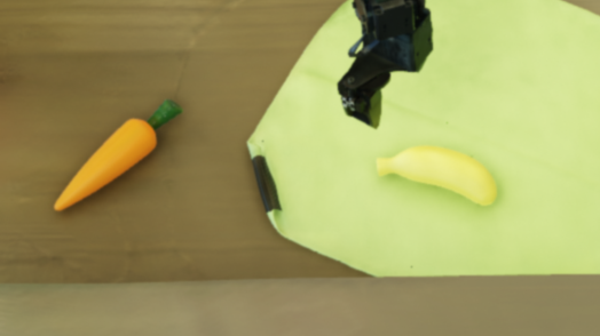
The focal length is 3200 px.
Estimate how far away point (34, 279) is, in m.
2.437
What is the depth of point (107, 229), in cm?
246.3
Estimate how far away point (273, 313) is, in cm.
228.1
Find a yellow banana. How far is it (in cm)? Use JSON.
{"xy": [471, 170], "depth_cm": 246.4}
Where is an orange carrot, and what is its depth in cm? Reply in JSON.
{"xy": [112, 160], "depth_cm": 246.8}
